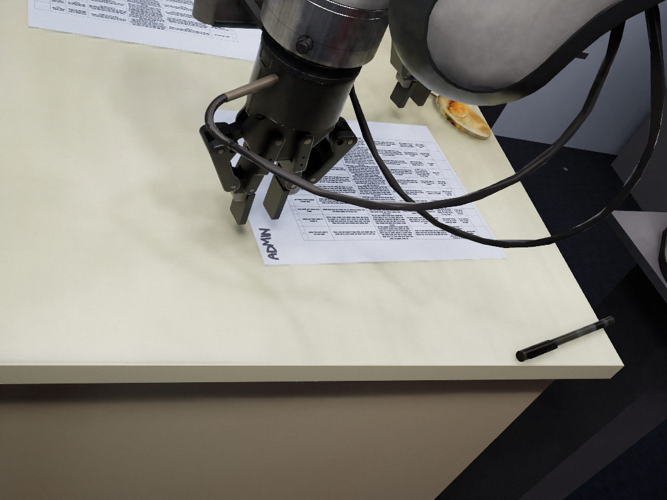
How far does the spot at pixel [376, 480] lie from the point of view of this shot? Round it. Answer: 87 centimeters
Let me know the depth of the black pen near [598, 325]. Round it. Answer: 74 centimeters
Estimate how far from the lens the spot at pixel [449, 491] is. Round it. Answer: 129 centimeters
